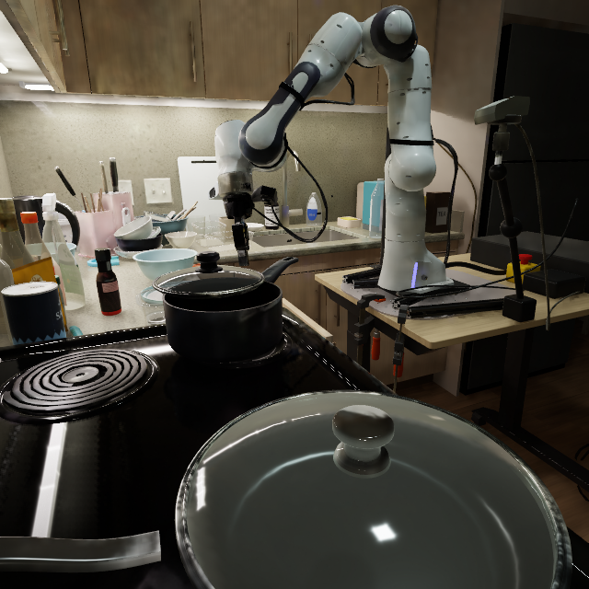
- Determine whether the spot at pixel x=42, y=574 or the spot at pixel x=103, y=483 is closer to the camera.
a) the spot at pixel x=42, y=574
b) the spot at pixel x=103, y=483
- a
- how far between the spot at pixel x=48, y=146 and the spot at pixel x=421, y=393
a) 2.14 metres
b) 1.00 metres
c) 0.47 metres
- a
- From this vantage point, how far off is the spot at pixel x=259, y=297?
a) 0.78 metres
b) 1.65 metres
- a
